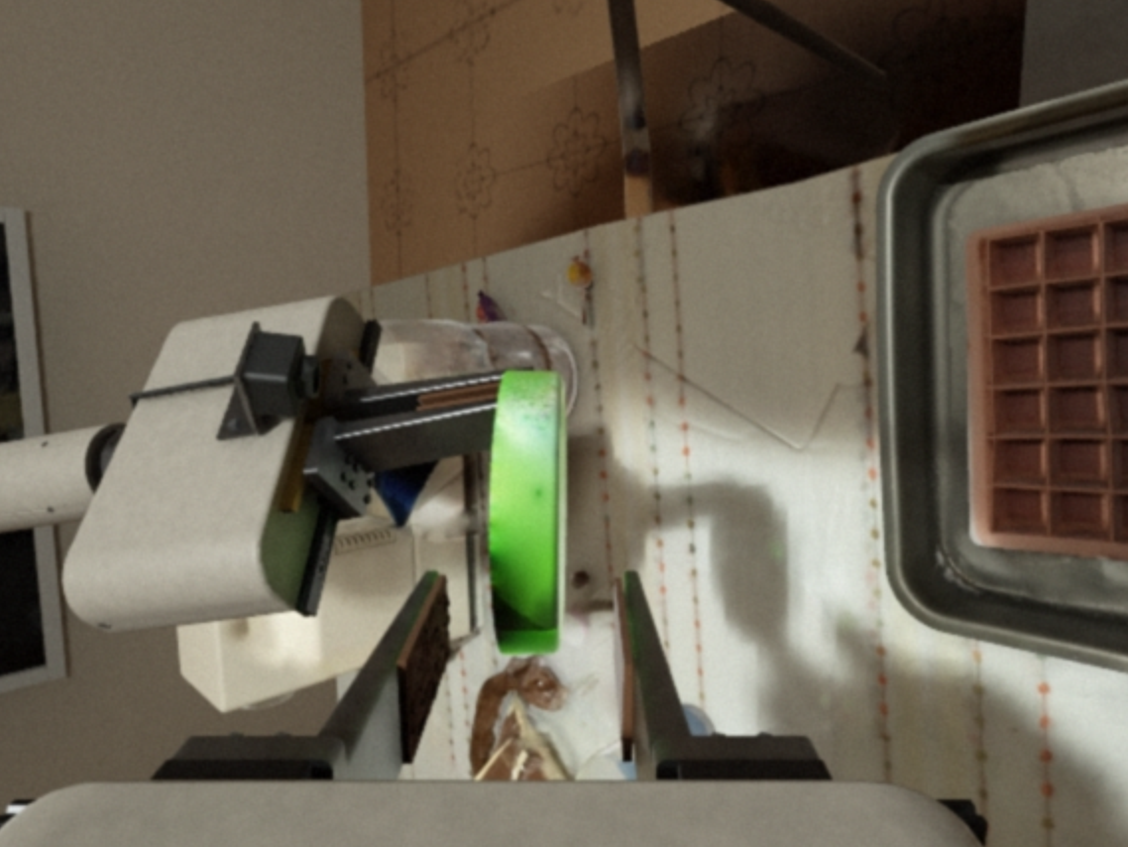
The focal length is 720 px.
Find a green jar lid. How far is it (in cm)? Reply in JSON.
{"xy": [534, 629], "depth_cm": 22.3}
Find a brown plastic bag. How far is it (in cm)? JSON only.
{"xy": [524, 681], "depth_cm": 76.7}
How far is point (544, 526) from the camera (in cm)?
21.0
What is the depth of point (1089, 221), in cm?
38.3
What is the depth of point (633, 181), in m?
0.759
